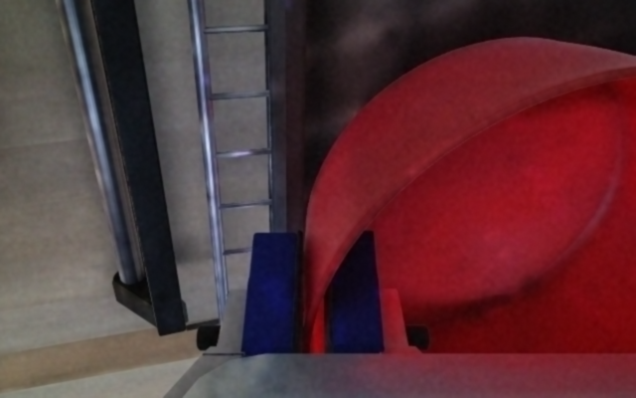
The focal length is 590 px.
Q: How distant is the surface at (109,66) from the surface at (438,75)? (in centimeters) Leave out the unit.
A: 14.3
Q: I need to know which is nearer the camera, the surface at (172,357) or the surface at (534,91).
A: surface at (534,91)
Q: Which sits closer to the camera, the surface at (518,201) or the surface at (438,75), in this frame?
A: surface at (438,75)
Q: How far apart, point to point, are the surface at (518,201) and the surface at (347,273)? (in centimeters) Leave out the unit.
A: 7.2
